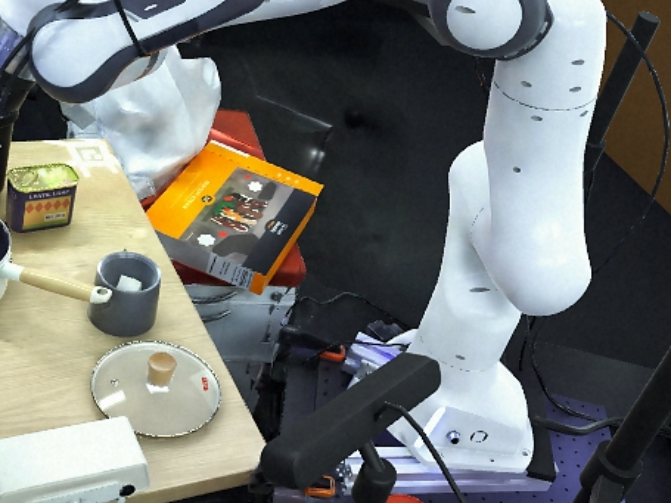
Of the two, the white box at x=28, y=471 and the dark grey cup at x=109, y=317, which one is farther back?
Looks like the dark grey cup.
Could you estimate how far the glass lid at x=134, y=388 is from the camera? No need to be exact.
It's roughly 1.3 meters from the lens.
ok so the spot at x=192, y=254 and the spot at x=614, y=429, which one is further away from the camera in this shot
The spot at x=192, y=254 is further away.
